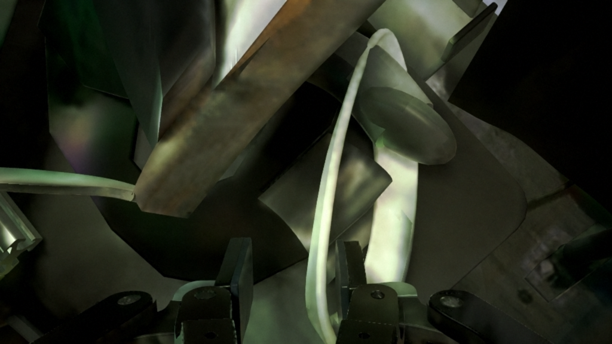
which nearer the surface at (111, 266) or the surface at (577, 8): the surface at (111, 266)
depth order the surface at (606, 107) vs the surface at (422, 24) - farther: the surface at (606, 107)
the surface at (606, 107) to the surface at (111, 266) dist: 804 millimetres
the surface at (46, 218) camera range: 261 millimetres
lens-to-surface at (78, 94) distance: 268 millimetres
